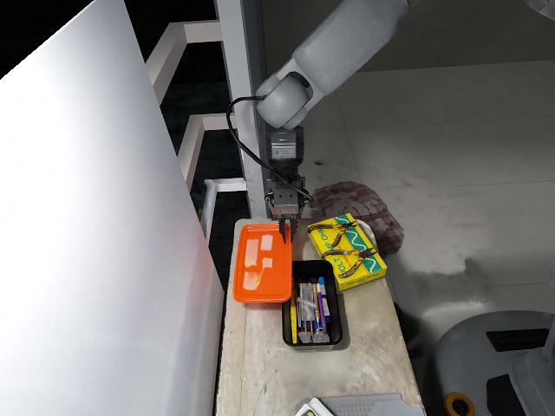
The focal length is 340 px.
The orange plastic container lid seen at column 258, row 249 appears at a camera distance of 759 millimeters.
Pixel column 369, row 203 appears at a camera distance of 1761 millimeters.
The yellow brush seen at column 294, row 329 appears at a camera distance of 708 millimeters.
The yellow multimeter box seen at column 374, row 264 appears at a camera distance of 781 millimeters.
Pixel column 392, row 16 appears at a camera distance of 530 millimeters.
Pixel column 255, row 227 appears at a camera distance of 799 millimeters.
